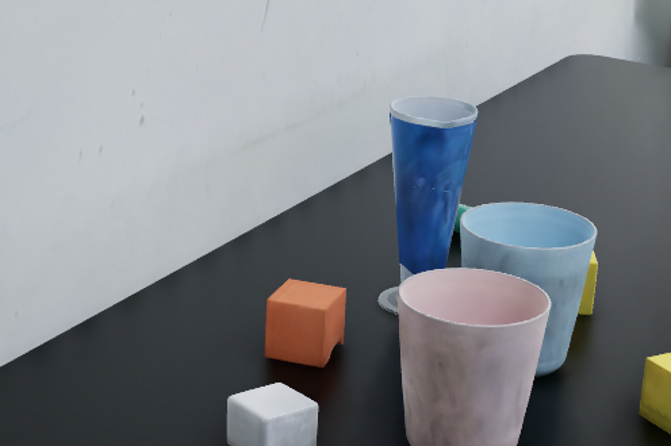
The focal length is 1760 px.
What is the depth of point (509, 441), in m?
0.878
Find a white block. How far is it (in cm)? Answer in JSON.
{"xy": [290, 425], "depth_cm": 86.0}
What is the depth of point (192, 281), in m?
1.078
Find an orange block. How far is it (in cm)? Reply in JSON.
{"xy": [295, 306], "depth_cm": 96.6}
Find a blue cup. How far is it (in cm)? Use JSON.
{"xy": [445, 149], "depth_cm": 102.1}
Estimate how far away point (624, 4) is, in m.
1.854
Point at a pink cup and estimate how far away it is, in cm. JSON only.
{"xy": [453, 369], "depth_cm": 84.7}
